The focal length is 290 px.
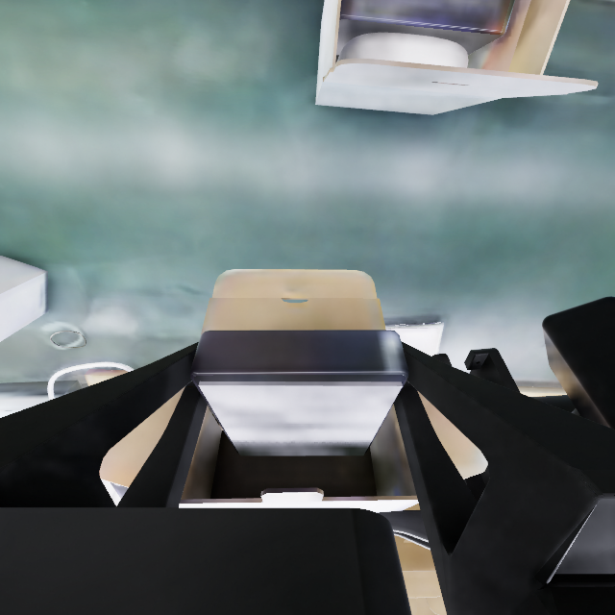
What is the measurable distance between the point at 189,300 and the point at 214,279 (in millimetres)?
43

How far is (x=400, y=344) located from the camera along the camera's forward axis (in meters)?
0.099

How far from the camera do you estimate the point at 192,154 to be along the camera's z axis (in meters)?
0.269

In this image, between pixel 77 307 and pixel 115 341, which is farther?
pixel 115 341

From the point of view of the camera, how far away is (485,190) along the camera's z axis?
288 mm

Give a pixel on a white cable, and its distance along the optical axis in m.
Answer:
(57, 375), 0.299 m

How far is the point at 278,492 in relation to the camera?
0.101 meters

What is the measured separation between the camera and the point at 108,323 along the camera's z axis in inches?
14.06

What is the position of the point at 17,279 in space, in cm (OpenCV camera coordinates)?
(-29.5, -2.9, 29.6)

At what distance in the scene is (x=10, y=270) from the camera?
30.1cm

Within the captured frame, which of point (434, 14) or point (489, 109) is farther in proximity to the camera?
point (489, 109)

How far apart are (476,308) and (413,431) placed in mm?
315

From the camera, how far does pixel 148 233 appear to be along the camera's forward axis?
0.304m

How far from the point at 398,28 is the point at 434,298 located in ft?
0.839

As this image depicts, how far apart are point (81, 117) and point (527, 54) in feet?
1.083

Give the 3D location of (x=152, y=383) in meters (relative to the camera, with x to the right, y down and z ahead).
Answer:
(-0.039, 0.019, 0.073)

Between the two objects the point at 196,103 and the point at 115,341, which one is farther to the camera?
the point at 115,341

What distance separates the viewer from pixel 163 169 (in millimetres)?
275

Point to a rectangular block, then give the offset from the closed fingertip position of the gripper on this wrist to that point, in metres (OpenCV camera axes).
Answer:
[291, 421], offset (-0.004, 0.028, 0.001)
